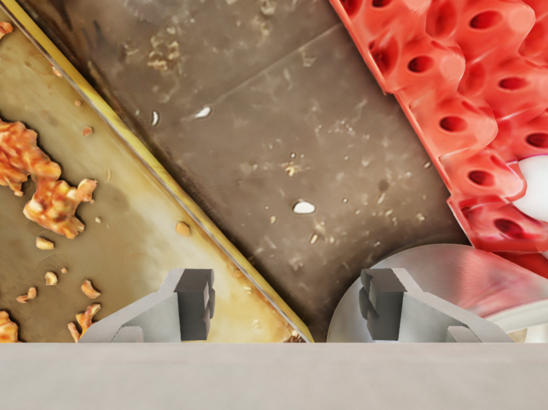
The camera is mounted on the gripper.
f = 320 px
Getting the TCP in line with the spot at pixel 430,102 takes 10.4 cm right and 6.4 cm up.
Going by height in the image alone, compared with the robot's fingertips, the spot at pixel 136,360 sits lower.
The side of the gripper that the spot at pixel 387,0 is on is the right.
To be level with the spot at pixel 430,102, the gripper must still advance 12.1 cm.
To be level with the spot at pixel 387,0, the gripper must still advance 10.4 cm.
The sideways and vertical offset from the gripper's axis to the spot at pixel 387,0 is 6.3 cm right and 12.3 cm up.
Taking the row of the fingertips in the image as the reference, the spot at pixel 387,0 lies above it.
